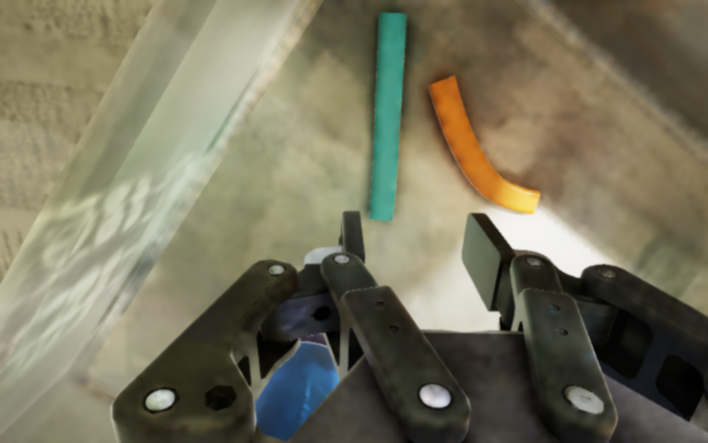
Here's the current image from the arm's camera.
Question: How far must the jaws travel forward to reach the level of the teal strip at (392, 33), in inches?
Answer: Roughly 4.4 inches.

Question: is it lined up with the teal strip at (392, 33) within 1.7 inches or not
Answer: Nope.

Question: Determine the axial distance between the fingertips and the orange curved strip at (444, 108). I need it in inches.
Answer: Roughly 4.1 inches.

